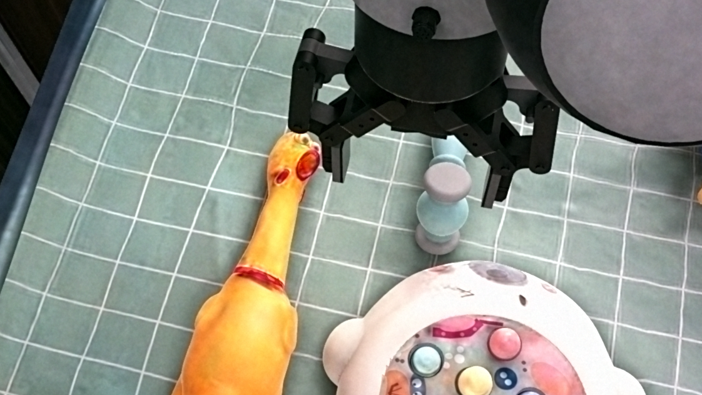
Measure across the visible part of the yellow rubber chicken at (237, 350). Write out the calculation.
Actual span: about 6.8 cm
Endpoints: (192, 336), (287, 366)
Span in the image = sqrt((287 - 192)^2 + (366 - 336)^2) = 100 px
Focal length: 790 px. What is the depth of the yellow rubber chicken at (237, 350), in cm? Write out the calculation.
Distance from the camera = focal length * actual span / span in the image = 790 * 6.8 / 100 = 53.7 cm
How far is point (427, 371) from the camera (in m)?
0.530
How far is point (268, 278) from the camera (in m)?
0.566
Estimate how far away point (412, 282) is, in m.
0.576
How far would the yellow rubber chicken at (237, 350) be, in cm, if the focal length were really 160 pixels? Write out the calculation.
Distance from the camera = focal length * actual span / span in the image = 160 * 6.8 / 100 = 10.9 cm
